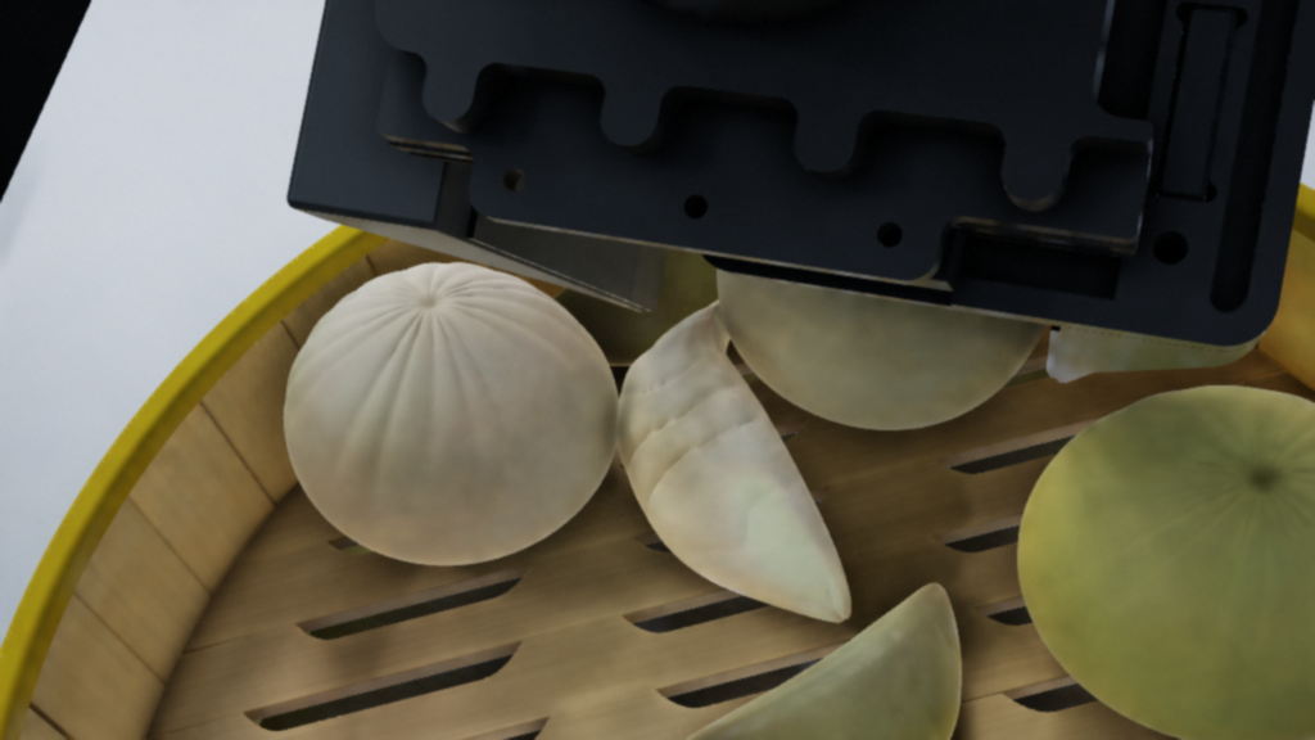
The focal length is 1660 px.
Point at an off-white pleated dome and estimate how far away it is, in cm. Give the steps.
Location: (450, 395)
Edge pixels: (336, 303), (559, 527)
Size in the image = √((559 - 336)² + (527 - 303)²) = 316 px
Actual size ≈ 4.8 cm
Depth = focal length × actual size / size in the image = 1660 × 4.8 / 316 = 25.2 cm
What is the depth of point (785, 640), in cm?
25.4
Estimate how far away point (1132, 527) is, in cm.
21.6
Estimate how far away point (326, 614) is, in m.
0.271
